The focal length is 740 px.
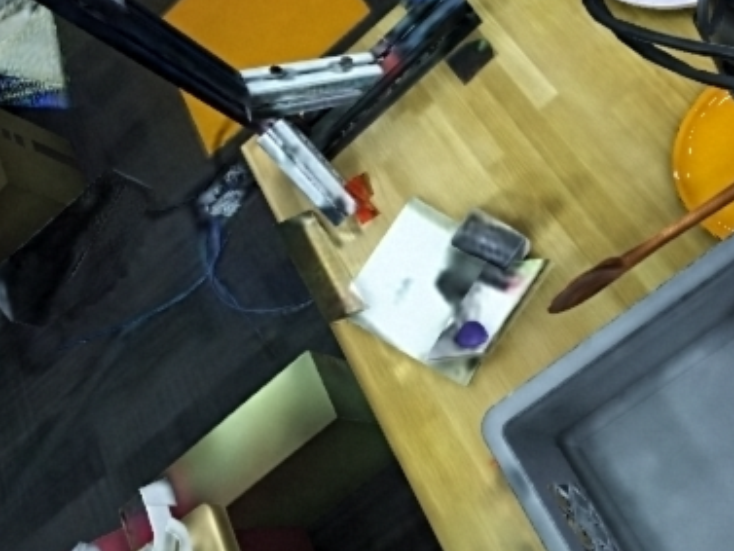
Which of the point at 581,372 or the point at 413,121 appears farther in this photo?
the point at 413,121

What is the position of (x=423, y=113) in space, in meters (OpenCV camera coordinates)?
(0.063, -0.179, 0.809)

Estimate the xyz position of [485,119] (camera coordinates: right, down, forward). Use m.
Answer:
(0.125, -0.164, 0.764)

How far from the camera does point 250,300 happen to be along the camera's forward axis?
6.052 feet

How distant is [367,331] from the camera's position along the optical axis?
776 mm

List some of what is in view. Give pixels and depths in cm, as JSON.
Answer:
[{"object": "white paper", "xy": [483, 302], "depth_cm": 68.6}, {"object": "brown wooden spoon", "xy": [618, 263], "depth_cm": 42.8}]

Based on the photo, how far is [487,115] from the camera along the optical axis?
0.764 metres

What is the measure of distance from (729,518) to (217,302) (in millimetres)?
1506

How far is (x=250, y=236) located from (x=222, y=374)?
0.350m

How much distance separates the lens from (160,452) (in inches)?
73.67

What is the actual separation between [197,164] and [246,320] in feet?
1.667

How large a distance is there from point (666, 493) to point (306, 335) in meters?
1.209

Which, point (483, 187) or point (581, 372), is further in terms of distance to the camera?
point (483, 187)

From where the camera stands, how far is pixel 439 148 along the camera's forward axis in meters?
0.786

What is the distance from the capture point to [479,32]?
31.35 inches

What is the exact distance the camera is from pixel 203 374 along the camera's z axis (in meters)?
1.863

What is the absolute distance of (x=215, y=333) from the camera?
187.8cm

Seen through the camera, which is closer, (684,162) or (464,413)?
(684,162)
